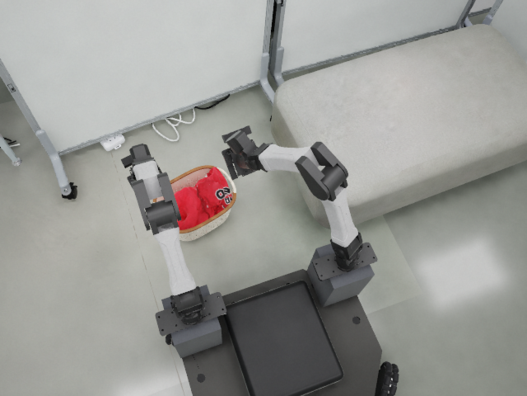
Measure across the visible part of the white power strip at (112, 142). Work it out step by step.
Real span ≈ 9.0 cm
Endpoints: (103, 146), (124, 139)
Span in pixels = √((124 - 103)² + (146 - 139)²) = 22 px
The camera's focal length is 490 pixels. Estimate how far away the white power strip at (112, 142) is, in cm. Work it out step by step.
Distance from the camera = focal length · real span / span in pixels = 490 · 9.0 / 22 = 200.5 cm
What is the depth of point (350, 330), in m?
1.665
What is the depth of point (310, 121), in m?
1.818
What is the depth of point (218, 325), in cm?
143.1
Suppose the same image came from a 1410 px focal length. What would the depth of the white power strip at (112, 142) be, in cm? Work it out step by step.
Distance from the camera = focal length · real span / span in pixels = 1410 · 9.0 / 22 = 576.8 cm
